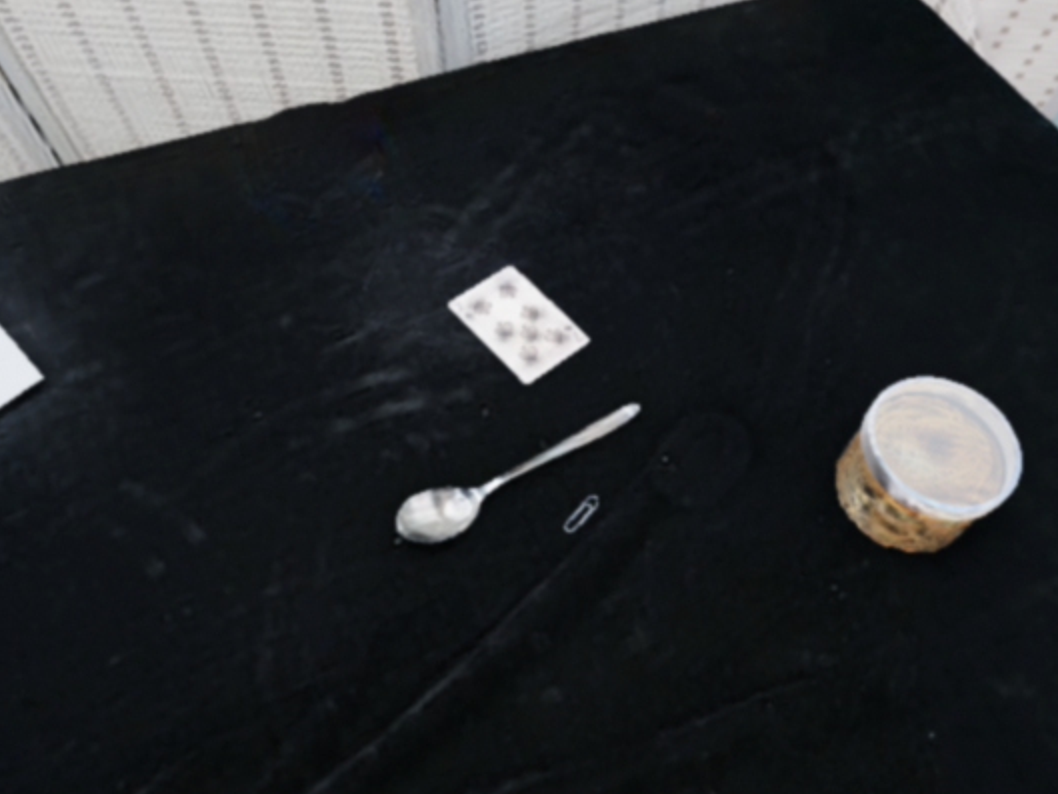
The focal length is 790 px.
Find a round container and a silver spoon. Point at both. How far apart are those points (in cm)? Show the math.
Round container: pixel (919, 437), depth ≈ 43.8 cm
Silver spoon: pixel (423, 517), depth ≈ 45.3 cm
Gap across the image ≈ 28.2 cm
Depth gap = 45.3 - 43.8 = 1.5 cm
Total distance = √(gap across the image² + depth gap²) = √(28.2² + 1.5²) = 28.2 cm
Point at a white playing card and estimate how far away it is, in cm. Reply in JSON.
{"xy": [521, 321], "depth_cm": 53.5}
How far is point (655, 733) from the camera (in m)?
0.406
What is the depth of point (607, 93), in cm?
66.8
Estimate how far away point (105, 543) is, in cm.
43.9
